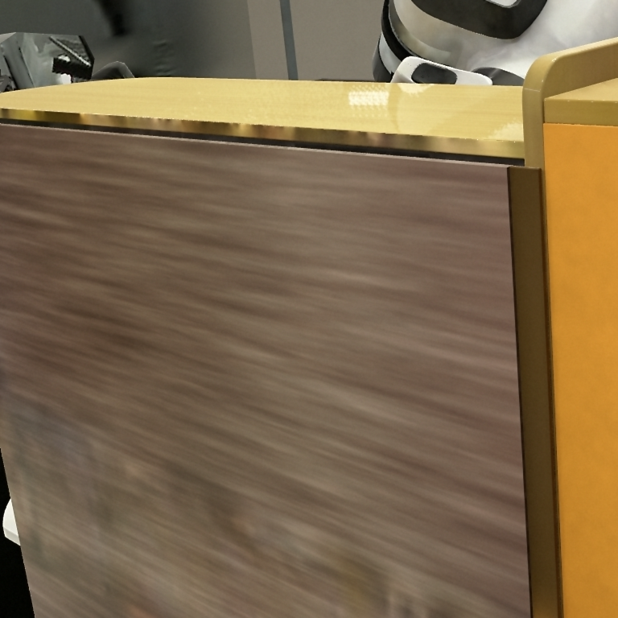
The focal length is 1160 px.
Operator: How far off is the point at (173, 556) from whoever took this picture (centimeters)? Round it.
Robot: 91 centimeters
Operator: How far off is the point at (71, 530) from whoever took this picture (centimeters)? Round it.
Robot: 103 centimeters
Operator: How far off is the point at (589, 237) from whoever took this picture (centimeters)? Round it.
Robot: 55 centimeters
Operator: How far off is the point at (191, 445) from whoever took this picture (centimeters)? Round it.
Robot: 84 centimeters
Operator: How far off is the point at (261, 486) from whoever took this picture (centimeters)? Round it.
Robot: 79 centimeters
